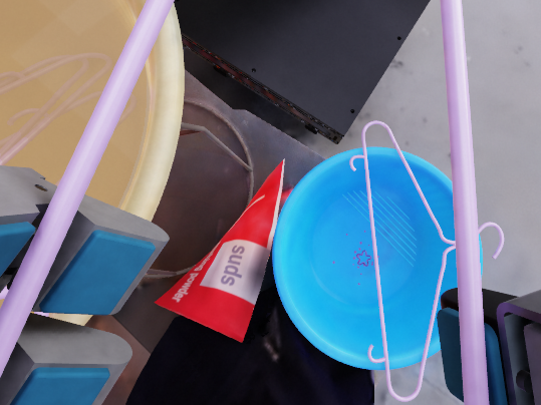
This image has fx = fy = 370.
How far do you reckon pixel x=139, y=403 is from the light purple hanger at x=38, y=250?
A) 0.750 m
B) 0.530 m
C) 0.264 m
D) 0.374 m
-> A) 0.750 m
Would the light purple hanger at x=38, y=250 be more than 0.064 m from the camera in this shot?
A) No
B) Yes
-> B) Yes
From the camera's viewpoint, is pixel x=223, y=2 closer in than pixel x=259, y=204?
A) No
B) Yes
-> A) No
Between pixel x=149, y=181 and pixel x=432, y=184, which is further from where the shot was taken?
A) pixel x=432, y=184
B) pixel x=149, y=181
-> A) pixel x=432, y=184
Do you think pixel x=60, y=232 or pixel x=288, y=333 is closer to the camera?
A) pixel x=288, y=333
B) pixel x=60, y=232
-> B) pixel x=60, y=232
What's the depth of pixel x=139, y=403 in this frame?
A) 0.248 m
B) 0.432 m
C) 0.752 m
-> C) 0.752 m
